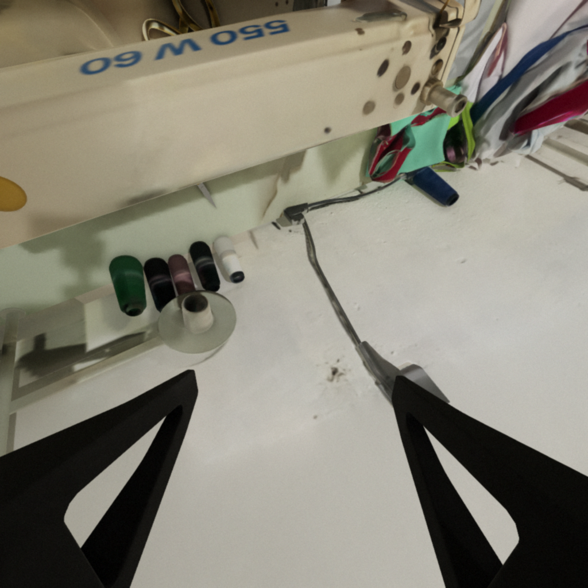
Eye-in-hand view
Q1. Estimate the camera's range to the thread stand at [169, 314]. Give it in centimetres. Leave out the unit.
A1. 42.7

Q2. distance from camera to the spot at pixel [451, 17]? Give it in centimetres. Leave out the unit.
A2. 20.4

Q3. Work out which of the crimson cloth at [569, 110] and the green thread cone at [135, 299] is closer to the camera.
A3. green thread cone

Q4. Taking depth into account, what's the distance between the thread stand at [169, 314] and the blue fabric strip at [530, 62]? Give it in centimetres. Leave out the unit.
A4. 82.2

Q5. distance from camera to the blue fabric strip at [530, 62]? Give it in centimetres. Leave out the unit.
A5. 47.6

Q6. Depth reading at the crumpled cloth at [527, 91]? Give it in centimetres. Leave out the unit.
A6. 48.6

